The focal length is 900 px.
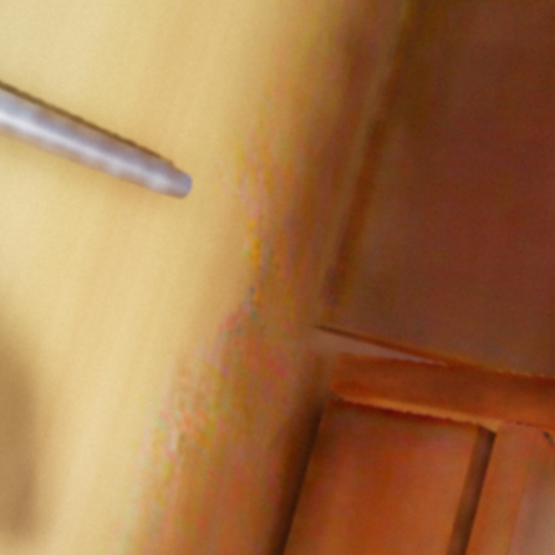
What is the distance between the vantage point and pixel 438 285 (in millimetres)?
294

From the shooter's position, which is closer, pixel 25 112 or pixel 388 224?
pixel 25 112

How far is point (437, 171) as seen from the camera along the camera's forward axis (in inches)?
11.96

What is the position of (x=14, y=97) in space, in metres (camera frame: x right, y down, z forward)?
(-0.058, -0.040, 0.200)

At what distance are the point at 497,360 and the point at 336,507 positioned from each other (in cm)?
6.7

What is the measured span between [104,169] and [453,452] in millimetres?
127

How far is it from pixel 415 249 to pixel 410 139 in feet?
0.122

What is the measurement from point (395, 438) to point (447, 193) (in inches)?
3.23

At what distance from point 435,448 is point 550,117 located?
0.381 feet

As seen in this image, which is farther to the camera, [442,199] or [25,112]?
[442,199]

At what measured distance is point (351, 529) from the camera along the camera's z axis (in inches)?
10.75

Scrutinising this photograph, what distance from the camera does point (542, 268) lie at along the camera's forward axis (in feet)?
0.968

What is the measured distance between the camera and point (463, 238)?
0.298 metres

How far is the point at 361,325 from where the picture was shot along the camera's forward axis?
0.291 metres

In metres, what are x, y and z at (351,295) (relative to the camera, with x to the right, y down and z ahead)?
(0.023, 0.006, 0.294)

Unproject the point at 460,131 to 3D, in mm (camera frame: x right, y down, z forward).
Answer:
(58, -47, 307)

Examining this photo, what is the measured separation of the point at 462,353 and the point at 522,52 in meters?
0.102

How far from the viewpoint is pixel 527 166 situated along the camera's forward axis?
304 mm

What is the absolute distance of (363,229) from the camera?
0.982 ft

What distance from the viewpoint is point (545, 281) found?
0.964 feet
